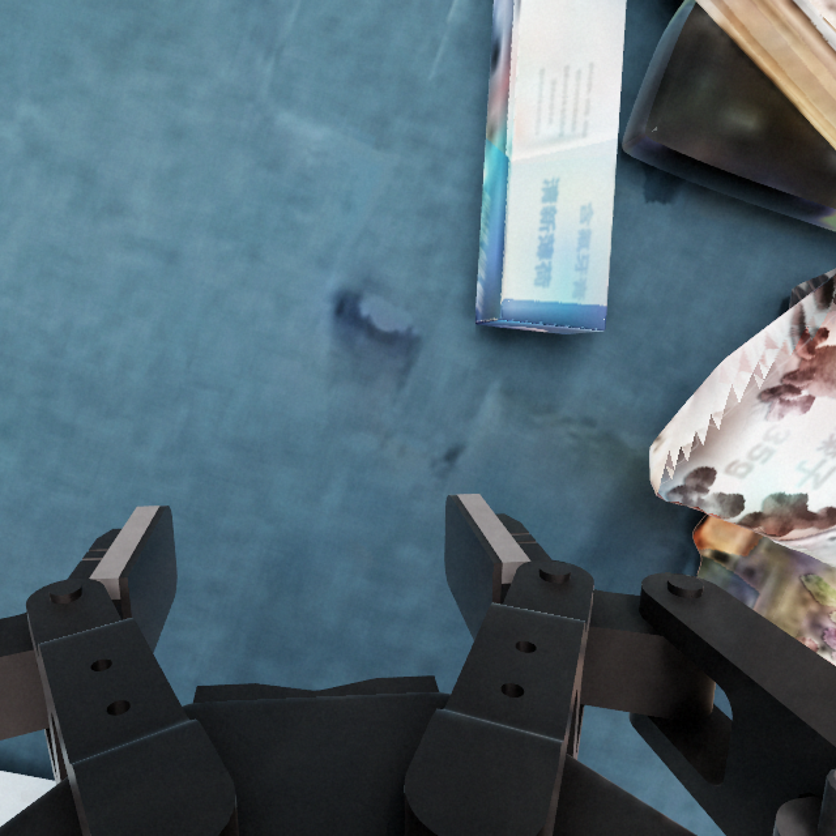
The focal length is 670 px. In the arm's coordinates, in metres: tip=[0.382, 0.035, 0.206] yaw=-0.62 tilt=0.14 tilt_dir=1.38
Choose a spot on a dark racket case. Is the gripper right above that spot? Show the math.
Dark racket case: at (726, 139)
Going straight down, the gripper lands at: (324, 450)
Offset right in the image ≈ 0.146 m
Offset up in the image ≈ 0.110 m
Image right, in the arm's axes = (cos(yaw), sin(yaw)) = (cos(-0.62), sin(-0.62)) = (0.814, -0.581)
Image up, in the arm's axes = (-sin(yaw), cos(yaw)) = (0.581, 0.814)
Move = offset right · image right + offset up · image up = 0.146 · (0.814, -0.581) + 0.110 · (0.581, 0.814) = (0.183, 0.005) m
Goal = tip + move = (0.382, 0.035) + (0.183, 0.005) = (0.565, 0.040) m
Length of the move = √(0.183² + 0.005²) = 0.183 m
Lined up (within 0.02 m)? 0.183 ≥ 0.02, so no
